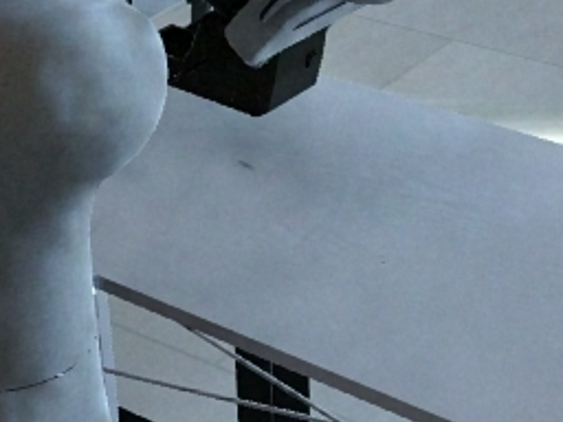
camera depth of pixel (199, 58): 1.41 m
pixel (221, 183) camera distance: 1.43 m
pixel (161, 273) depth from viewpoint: 1.30 m
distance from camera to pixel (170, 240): 1.34 m
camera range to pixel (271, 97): 1.37 m
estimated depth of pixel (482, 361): 1.19 m
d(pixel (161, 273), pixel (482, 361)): 0.27 m
